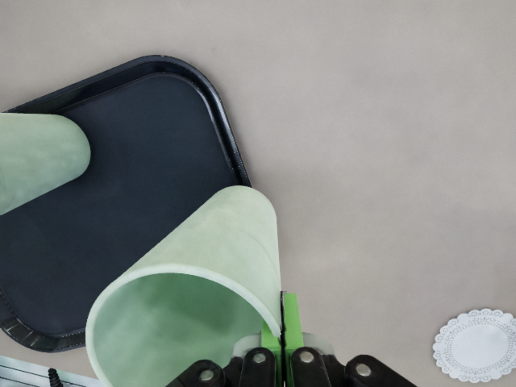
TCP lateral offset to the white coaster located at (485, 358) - right 23.8 cm
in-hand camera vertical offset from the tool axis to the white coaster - down 17.0 cm
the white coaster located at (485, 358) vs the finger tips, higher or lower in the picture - lower
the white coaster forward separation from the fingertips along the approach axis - 15.6 cm
